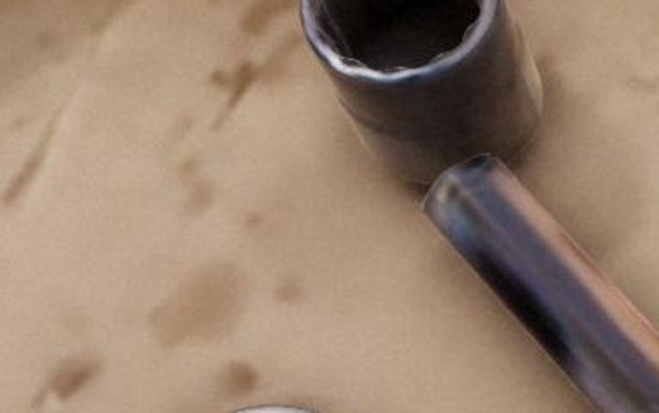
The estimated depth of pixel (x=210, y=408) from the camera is 28.5 centimetres.
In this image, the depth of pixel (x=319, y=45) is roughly 27.4 centimetres.
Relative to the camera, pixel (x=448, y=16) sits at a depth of 29.3 centimetres.
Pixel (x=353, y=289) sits 28.8 centimetres from the camera.
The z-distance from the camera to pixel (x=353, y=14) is 28.9 centimetres.
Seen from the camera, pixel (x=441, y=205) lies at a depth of 27.3 centimetres.
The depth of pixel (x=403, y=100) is 27.2 centimetres.
